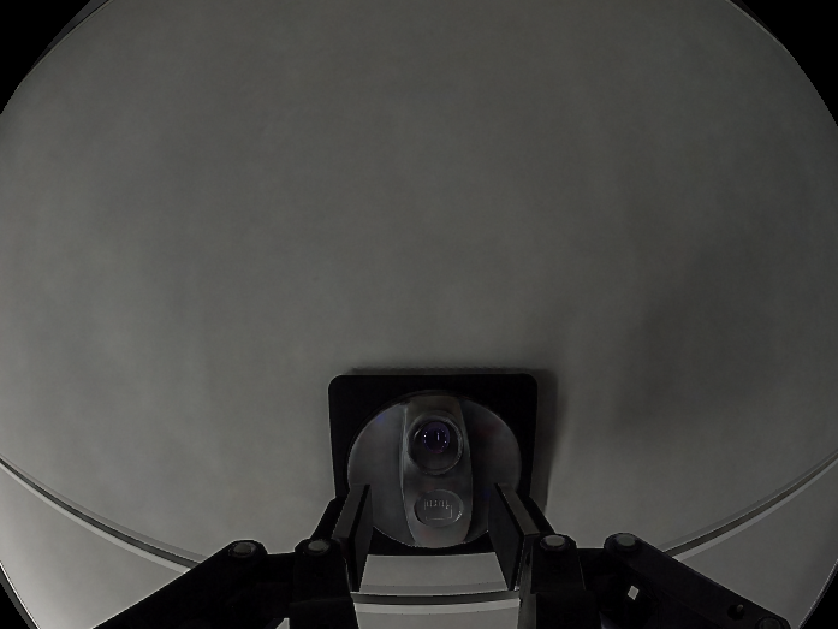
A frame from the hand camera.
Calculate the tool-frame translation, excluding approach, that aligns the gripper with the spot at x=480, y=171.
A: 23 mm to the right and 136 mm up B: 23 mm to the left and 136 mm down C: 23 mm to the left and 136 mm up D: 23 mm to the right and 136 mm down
A
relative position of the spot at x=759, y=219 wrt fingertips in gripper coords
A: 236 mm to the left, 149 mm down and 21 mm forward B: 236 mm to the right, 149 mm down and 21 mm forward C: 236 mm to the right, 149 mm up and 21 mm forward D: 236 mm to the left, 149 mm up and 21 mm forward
C
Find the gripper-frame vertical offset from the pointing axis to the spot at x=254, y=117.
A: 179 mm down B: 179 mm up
B
